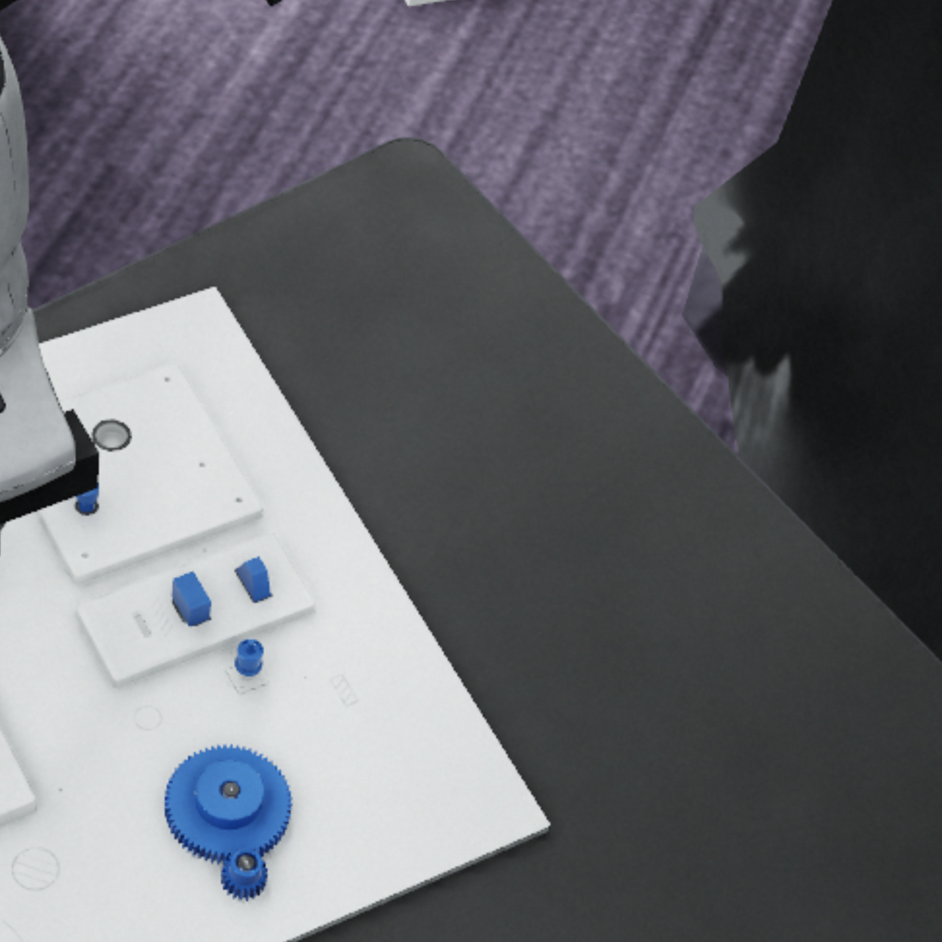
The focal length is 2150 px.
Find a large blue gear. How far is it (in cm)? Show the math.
Pixel: (254, 803)
Opposite edges: (164, 804), (292, 804)
Size in pixels = 292 - 164 = 128 px
Physical size: about 6.3 cm
Depth = focal length * physical size / size in pixels = 2150 * 6.3 / 128 = 105.8 cm
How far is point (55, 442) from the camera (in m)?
0.852
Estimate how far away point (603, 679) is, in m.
1.134
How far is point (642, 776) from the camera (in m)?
1.104
